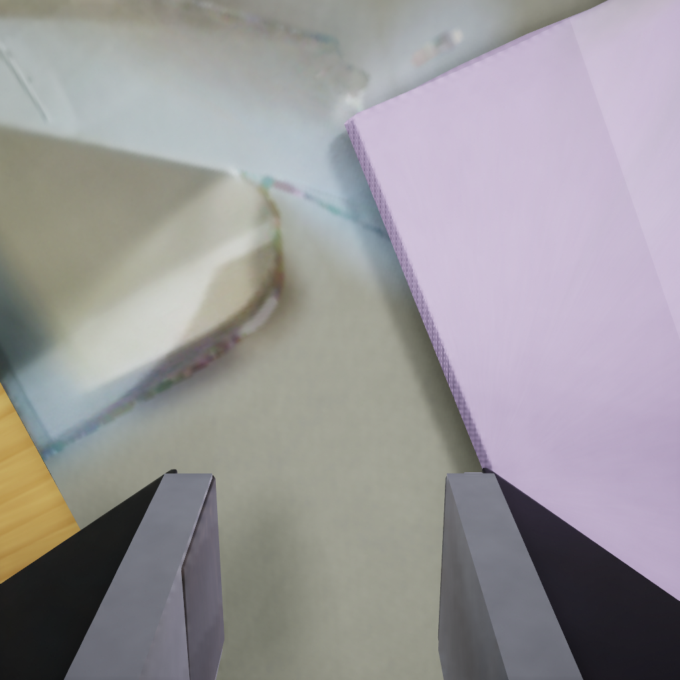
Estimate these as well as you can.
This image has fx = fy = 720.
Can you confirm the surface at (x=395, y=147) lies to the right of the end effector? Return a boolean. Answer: true
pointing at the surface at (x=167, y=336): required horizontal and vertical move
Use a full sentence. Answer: Aligning the claw with the surface at (x=167, y=336) in the end effector's frame takes 4.2 cm left and 0.5 cm up.
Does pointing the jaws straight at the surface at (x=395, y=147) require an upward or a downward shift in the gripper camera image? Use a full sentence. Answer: Pointing the TCP at the surface at (x=395, y=147) means moving it in the image up.
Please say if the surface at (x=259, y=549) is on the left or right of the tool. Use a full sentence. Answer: Measured against the claw, the surface at (x=259, y=549) lies left.
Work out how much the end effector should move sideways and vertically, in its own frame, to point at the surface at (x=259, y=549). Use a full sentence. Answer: In gripper coordinates, pointing the fingers straight at the surface at (x=259, y=549) calls for a shift of 2.0 cm left and 5.1 cm down.
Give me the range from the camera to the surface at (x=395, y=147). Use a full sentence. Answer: The camera sees the surface at (x=395, y=147) at a depth of 13.6 cm.
